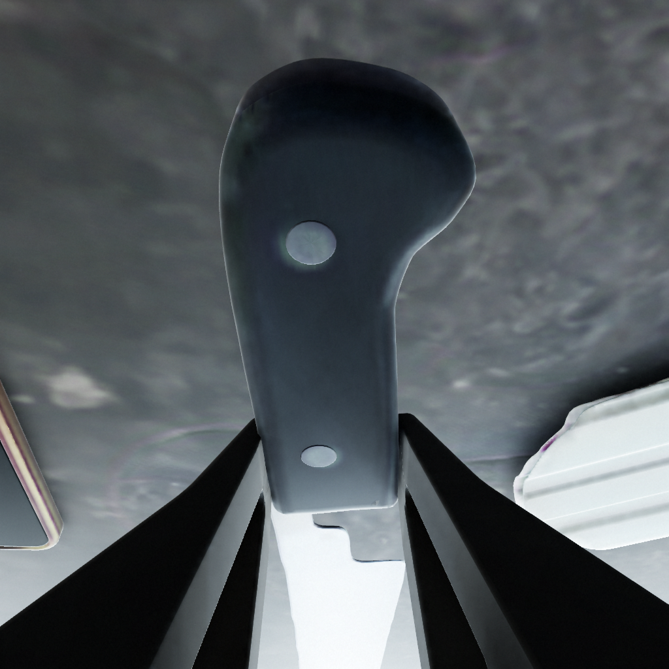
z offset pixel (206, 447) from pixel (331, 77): 6 inches
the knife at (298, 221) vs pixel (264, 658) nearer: the knife at (298, 221)
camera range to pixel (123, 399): 8 inches
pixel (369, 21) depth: 5 inches
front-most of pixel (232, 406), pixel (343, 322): pixel (343, 322)
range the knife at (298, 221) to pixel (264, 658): 15 inches
